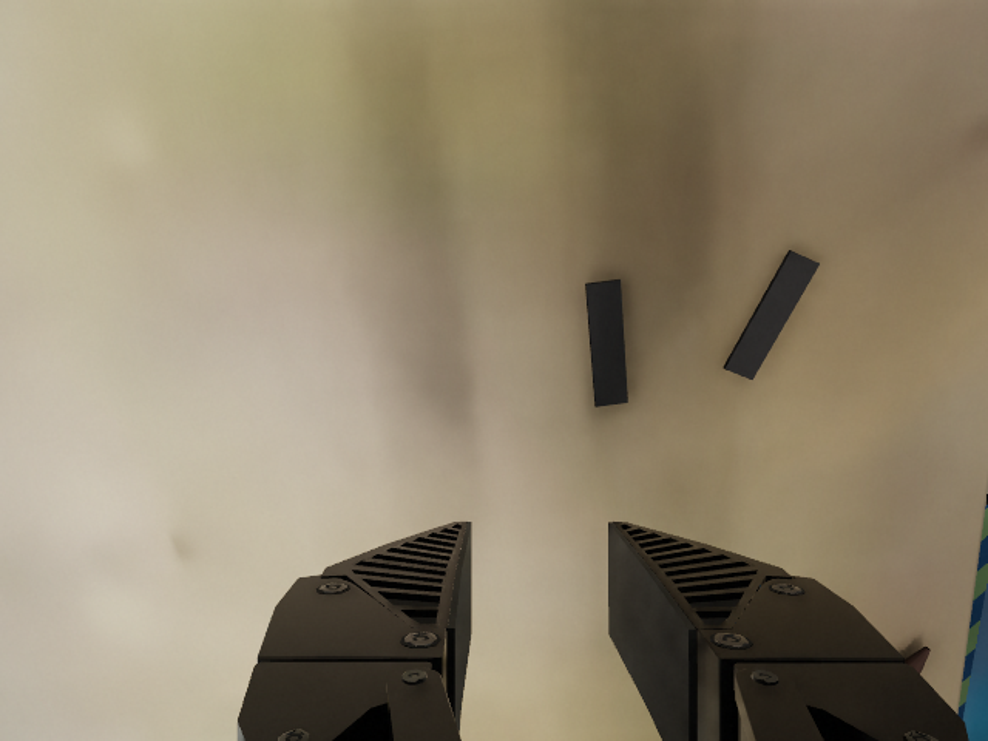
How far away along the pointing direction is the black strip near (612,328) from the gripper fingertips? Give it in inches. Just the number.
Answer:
1.1
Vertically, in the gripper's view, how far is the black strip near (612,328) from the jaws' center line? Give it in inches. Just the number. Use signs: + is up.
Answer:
2.5
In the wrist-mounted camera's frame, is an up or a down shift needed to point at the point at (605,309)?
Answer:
up
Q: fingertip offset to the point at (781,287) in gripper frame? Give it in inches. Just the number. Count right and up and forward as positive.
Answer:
2.8, 2.9, 1.0
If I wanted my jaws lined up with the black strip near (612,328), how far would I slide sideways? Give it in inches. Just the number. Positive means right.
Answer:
0.9
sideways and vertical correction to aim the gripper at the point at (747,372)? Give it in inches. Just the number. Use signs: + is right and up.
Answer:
2.5, 2.0
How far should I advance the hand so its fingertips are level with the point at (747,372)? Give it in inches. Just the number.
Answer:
1.4
